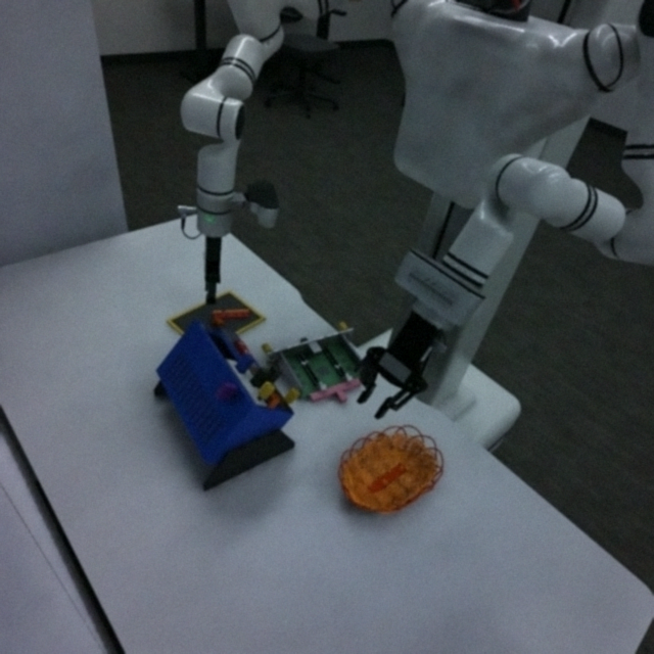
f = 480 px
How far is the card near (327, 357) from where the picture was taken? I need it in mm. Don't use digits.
Nine hundred nine millimetres.

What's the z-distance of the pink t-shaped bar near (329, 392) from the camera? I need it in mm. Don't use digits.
Eight hundred forty-nine millimetres.

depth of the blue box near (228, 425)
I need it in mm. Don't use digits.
Six hundred fifty-four millimetres.

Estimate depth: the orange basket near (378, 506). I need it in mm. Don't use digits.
Seven hundred nine millimetres.

